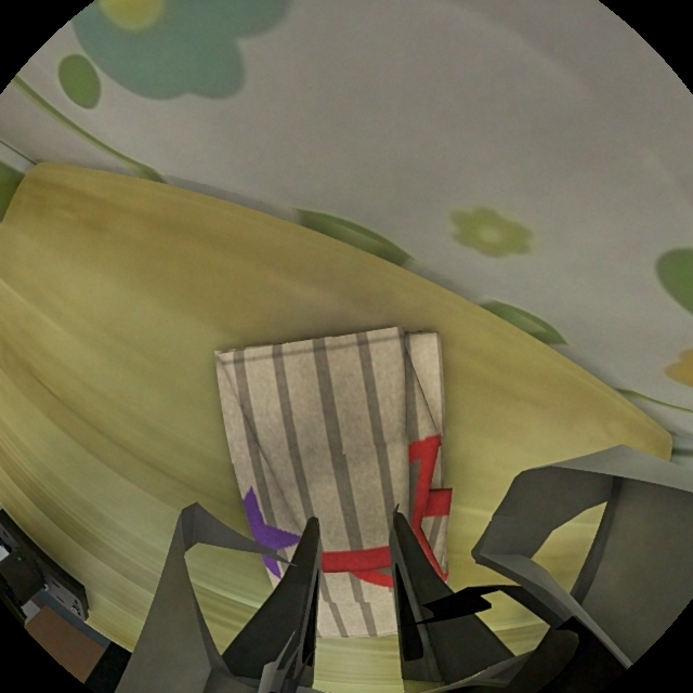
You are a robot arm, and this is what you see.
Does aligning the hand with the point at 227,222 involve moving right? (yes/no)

no

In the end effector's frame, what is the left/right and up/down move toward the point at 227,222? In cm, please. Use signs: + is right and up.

(-8.9, 10.4)

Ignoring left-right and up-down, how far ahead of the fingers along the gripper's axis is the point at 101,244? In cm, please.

14.0

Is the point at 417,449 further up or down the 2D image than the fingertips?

up

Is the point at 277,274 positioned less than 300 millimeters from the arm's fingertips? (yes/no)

yes

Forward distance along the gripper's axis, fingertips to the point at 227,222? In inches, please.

5.9

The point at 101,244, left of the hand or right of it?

left

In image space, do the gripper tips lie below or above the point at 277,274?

below

